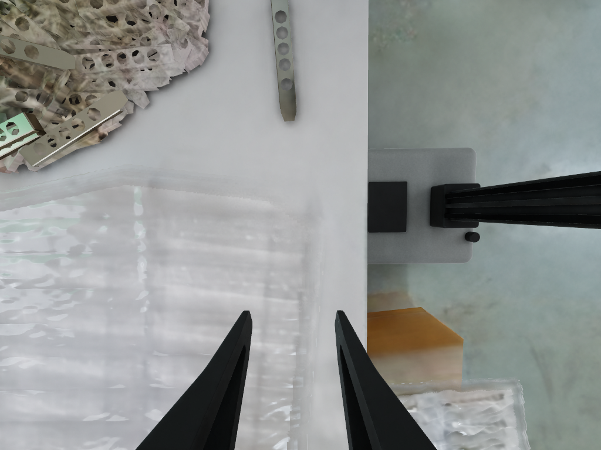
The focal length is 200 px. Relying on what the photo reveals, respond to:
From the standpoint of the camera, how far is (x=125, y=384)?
0.757 feet

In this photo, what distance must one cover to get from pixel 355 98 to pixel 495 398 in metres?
0.598

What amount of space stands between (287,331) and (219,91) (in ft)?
0.876

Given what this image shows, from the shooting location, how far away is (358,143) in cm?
21.7

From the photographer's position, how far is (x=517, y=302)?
40.07 inches

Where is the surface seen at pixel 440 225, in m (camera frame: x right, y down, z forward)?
(0.509, 0.003, 0.745)

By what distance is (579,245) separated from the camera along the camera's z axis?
997 mm

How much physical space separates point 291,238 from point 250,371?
0.156 meters

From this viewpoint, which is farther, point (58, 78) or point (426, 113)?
point (426, 113)

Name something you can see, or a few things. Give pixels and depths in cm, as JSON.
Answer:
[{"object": "metal bracket", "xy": [288, 112], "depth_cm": 20.7}, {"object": "perforated metal strip", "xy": [45, 57], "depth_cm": 19.2}]

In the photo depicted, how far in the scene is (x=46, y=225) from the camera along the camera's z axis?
0.220 m

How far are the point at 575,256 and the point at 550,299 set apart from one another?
240 mm

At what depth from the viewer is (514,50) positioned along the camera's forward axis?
94.3 centimetres

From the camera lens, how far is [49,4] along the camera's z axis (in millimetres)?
194

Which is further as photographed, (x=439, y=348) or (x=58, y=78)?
(x=439, y=348)

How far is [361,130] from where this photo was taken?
216 mm

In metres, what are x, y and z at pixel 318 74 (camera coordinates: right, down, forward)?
(0.019, -0.157, 0.212)

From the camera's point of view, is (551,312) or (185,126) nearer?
(185,126)
